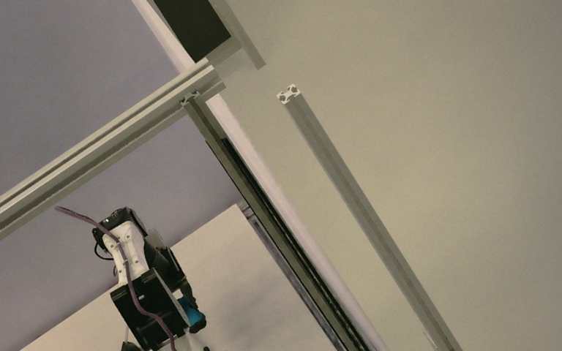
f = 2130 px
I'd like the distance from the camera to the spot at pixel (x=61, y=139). 4.25 meters.
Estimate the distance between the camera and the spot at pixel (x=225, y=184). 4.45 meters.
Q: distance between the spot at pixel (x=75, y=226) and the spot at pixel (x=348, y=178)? 1.34 meters.
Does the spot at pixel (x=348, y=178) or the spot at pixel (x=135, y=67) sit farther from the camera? The spot at pixel (x=135, y=67).
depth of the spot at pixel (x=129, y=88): 4.25 meters.
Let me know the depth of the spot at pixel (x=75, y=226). 4.37 meters.
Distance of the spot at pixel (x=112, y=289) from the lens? 4.46 meters.
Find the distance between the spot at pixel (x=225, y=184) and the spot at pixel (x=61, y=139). 0.39 meters.
